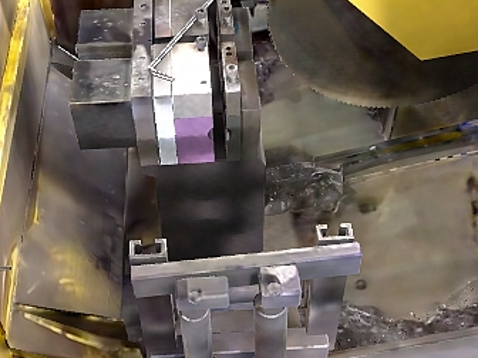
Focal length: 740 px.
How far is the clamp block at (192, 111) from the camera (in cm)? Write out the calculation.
Actual size ≈ 17.6 cm
Edge pixels: (189, 42), (195, 163)
Size in the image = √((195 - 189)² + (163 - 42)²) = 121 px
Depth = focal length · actual size / size in the image = 740 · 17.6 / 121 = 107.6 cm
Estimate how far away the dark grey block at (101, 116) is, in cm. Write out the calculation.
Actual size ≈ 12.9 cm
Edge pixels: (98, 59), (104, 148)
Size in the image = √((104 - 98)² + (148 - 59)²) = 89 px
Depth = focal length · actual size / size in the image = 740 · 12.9 / 89 = 107.3 cm
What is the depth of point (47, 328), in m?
1.12
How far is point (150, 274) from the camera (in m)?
0.76
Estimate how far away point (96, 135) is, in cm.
106.2
